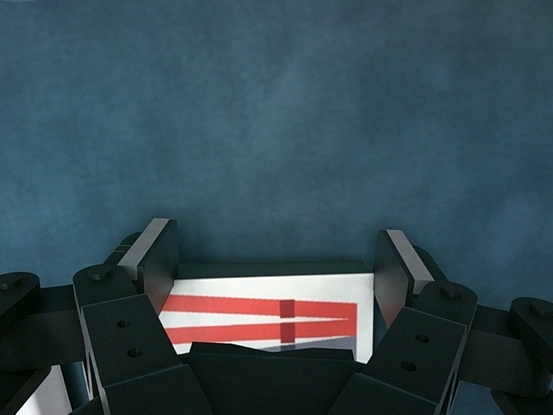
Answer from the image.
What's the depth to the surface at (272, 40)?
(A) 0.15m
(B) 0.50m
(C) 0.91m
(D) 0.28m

A

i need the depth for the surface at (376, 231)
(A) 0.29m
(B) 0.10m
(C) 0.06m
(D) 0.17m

D

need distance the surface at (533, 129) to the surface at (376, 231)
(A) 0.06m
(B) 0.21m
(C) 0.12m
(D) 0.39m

A

